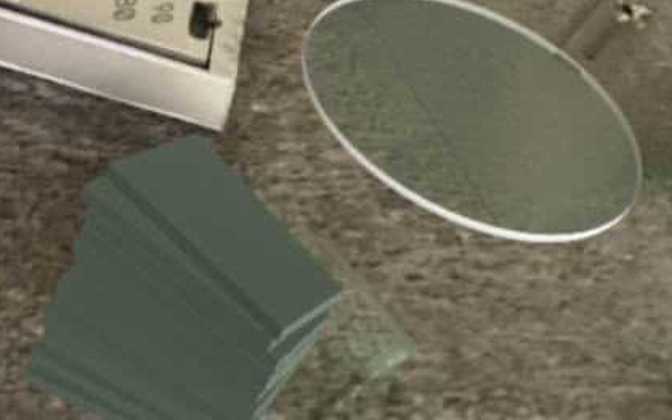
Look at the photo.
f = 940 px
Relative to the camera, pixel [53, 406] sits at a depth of 0.267 m.
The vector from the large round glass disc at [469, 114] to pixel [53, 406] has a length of 0.238 m.
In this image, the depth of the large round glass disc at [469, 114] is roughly 0.432 m.
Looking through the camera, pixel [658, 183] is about 0.453 m away.
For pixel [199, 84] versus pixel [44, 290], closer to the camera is pixel [44, 290].
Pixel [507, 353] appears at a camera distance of 0.339 m.
